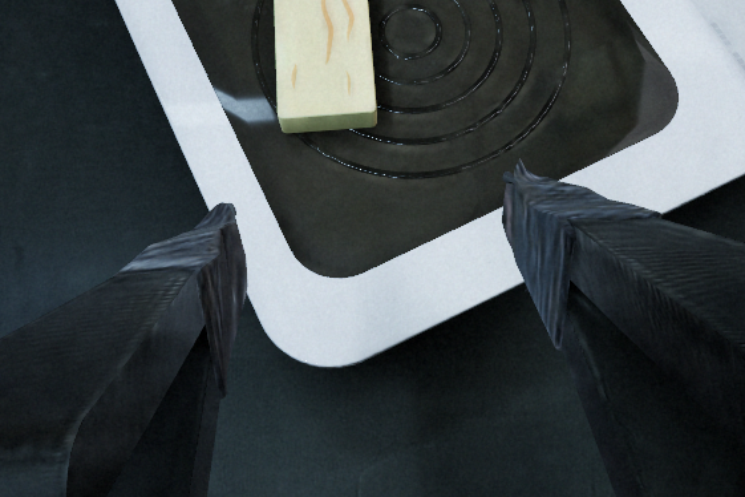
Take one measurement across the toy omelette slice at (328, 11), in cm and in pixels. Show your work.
True span ≈ 2.5 cm
Opposite edges: (275, 16), (368, 9)
Span in pixels = √((368 − 275)² + (16 − 9)²) = 93 px
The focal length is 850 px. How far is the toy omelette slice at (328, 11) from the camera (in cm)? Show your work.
Distance = focal length × true span / span in pixels = 850 × 2.5 / 93 = 22.8 cm
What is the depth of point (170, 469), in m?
0.114
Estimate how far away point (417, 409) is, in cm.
23.4
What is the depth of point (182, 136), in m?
0.227
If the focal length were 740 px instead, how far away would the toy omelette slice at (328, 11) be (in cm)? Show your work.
Distance = focal length × true span / span in pixels = 740 × 2.5 / 93 = 19.9 cm
